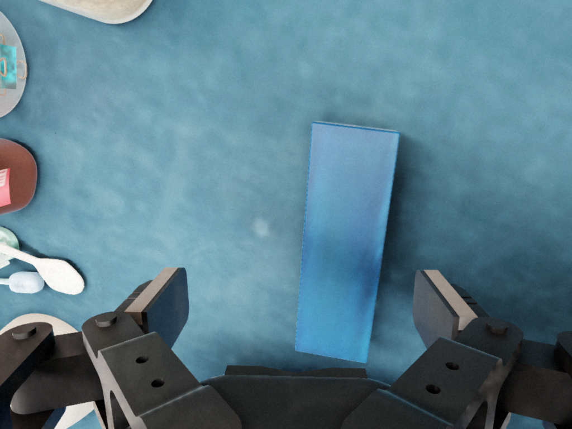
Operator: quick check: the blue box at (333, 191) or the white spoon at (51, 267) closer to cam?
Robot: The blue box
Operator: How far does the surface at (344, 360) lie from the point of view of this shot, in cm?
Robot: 31.7 centimeters
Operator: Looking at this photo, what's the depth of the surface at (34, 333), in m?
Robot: 0.098 meters
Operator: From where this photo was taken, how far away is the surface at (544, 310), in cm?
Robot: 27.5 centimeters
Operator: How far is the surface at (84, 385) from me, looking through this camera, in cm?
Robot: 10.0 centimeters
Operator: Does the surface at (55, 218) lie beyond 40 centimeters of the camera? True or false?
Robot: False
